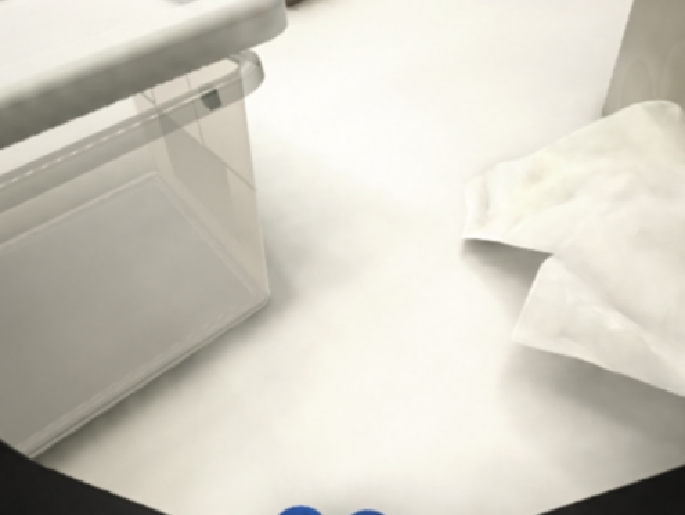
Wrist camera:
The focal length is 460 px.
Of the spot at <263, 440> and the storage box lid located at <133, 33>, nearest the camera position is the storage box lid located at <133, 33>.
As the crow flies, the spot at <469, 150> to the storage box lid located at <133, 33> is 213 mm.
The vector from the spot at <309, 344> to the spot at <253, 132> has a length of 199 mm.
The vector from the spot at <595, 170> to the spot at <316, 414> has a length of 153 mm.
The distance from the camera to the spot at <469, 150> comes out to 291 mm.
Along the camera's viewing axis, the spot at <316, 414> is 181 mm out.
Of the two, the spot at <253, 132> and the spot at <328, 381>, the farther is the spot at <253, 132>.
